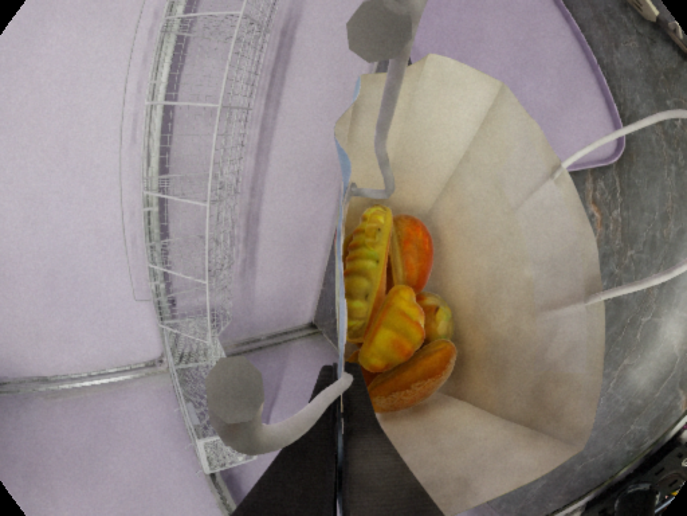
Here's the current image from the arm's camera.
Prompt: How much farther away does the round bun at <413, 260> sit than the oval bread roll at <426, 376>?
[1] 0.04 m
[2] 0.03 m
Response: 1

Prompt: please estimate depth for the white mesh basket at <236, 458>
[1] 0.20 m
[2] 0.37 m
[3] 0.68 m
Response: 2

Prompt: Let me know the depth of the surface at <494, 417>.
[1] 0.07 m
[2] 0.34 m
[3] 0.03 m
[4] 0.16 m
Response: 4

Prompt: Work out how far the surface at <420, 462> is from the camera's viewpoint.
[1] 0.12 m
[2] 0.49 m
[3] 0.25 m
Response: 1

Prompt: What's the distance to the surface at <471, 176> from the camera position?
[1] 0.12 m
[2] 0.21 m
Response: 2

